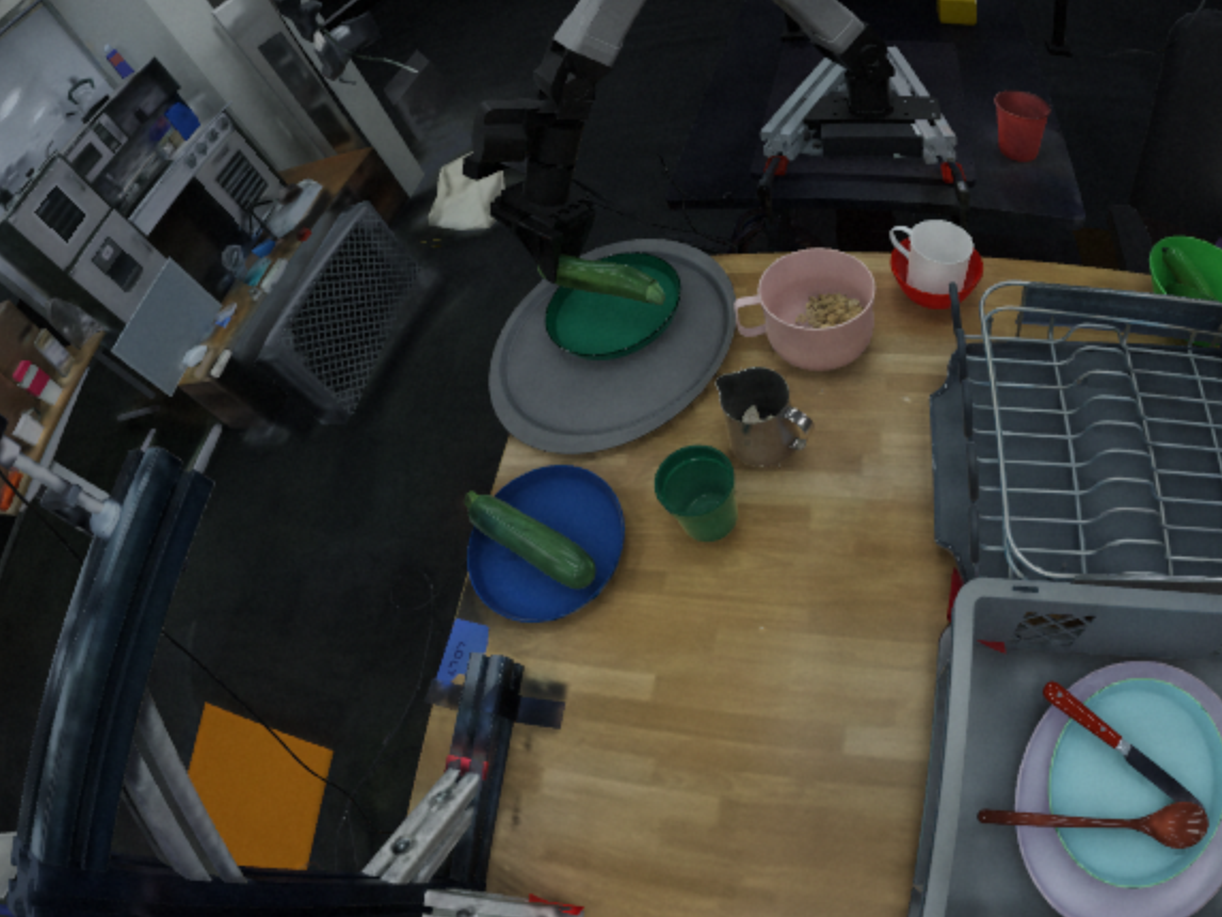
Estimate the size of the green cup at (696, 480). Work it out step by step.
Physical size ≈ 9.1 cm
Endpoints: (696, 446), (696, 539)
Size in the image = 539 - 446 = 93 px
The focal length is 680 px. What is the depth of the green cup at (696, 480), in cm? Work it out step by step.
Depth = focal length · physical size / size in the image = 680 · 9.1 / 93 = 66.5 cm
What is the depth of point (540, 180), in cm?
68.9
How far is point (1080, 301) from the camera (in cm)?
57.0
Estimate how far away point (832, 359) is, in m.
0.69
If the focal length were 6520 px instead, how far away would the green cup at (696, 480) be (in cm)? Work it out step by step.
Depth = focal length · physical size / size in the image = 6520 · 9.1 / 93 = 638.0 cm
